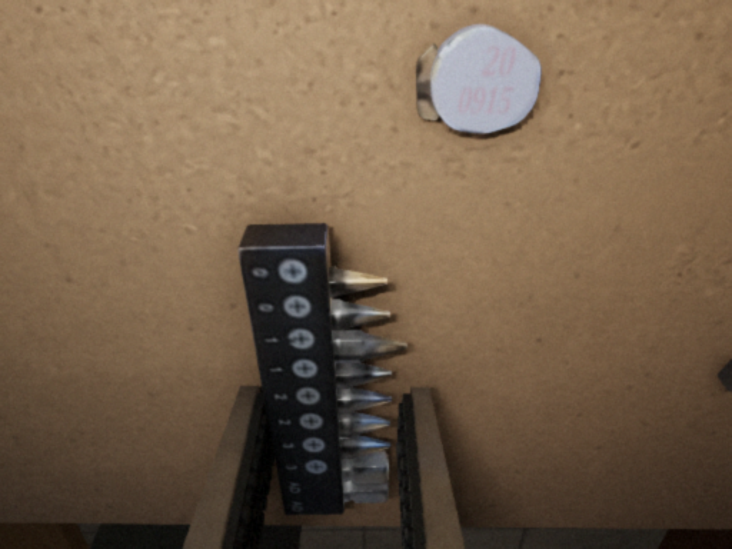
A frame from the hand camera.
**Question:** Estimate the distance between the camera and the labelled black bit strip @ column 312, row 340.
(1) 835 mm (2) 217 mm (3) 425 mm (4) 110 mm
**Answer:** (4)

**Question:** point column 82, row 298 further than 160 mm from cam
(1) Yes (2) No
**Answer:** (2)

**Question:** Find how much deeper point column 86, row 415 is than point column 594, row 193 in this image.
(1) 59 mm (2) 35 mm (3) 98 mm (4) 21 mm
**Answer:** (2)

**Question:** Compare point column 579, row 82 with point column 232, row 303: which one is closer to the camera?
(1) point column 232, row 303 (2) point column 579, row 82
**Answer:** (2)

